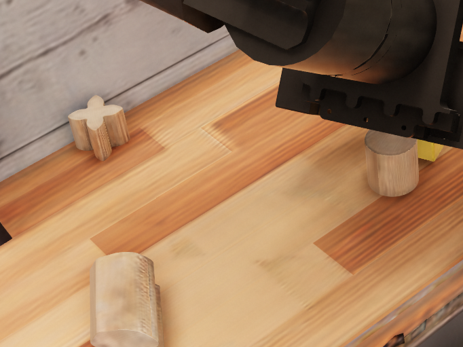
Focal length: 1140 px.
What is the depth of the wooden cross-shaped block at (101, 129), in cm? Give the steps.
Physical size ≈ 2.9 cm
Edges: (85, 108), (114, 146)
Apparent size = sqrt((114 - 85)^2 + (146 - 108)^2) = 48 px
Distance from the camera = focal length * physical size / apparent size = 1140 * 2.9 / 48 = 68.9 cm
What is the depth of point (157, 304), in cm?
56.7
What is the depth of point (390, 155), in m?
0.60
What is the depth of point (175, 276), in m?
0.59
